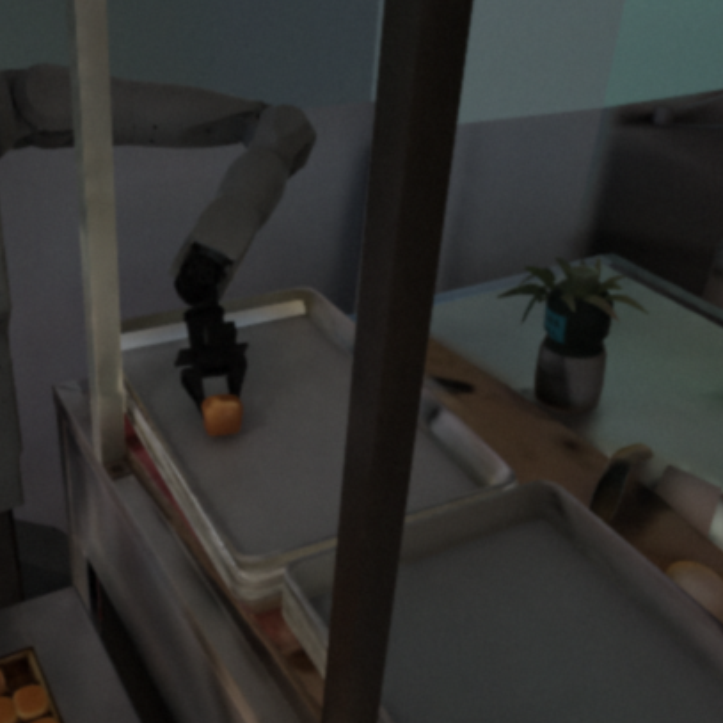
I want to know how far the plant at column 583, row 309 is from the camera.
4.9 feet
I want to know how far the golden loaf at column 221, row 416 is from the camera.
4.3 feet
I want to know how far the spot at pixel column 285, row 606 is from the camera.
3.5 feet
I want to know how far the spot at pixel column 32, row 68 is from the camera.
4.9 feet
I want to know how far the spot at pixel column 127, row 82 is from the camera.
5.1 feet
I want to know how far the spot at pixel column 32, row 555 is from the camera.
7.1 feet
Please tell me the depth of the spot at pixel column 235, row 590 as seen from the camera.
3.6 feet
Please give distance of the golden loaf at column 221, row 416 from the spot at pixel column 32, row 555.
3.6 feet
